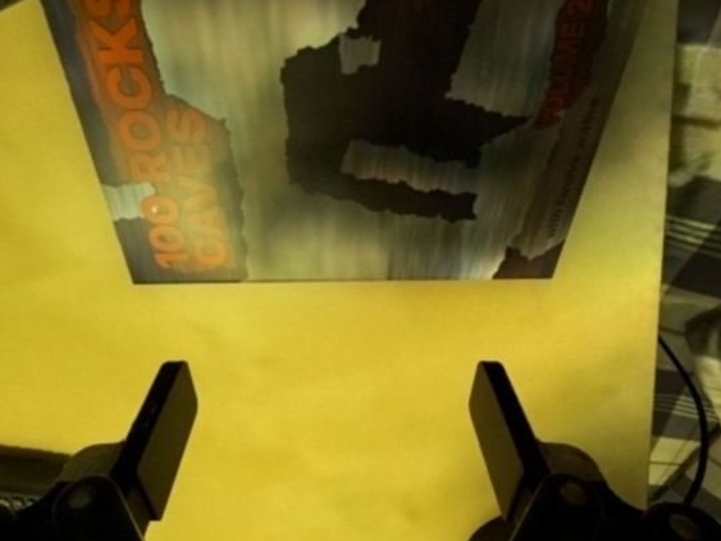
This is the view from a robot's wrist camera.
* **3D dist the book @ (361, 175) to the lamp cord @ (698, 473):** 33 centimeters.
* **the lamp cord @ (698, 473) distance to camera:** 30 centimeters.
* **the spot at pixel (588, 234) z distance from camera:** 20 centimeters.
* **the book @ (361, 175) camera distance:** 15 centimeters.
* **estimated depth of the spot at pixel (564, 36):** 13 centimeters.
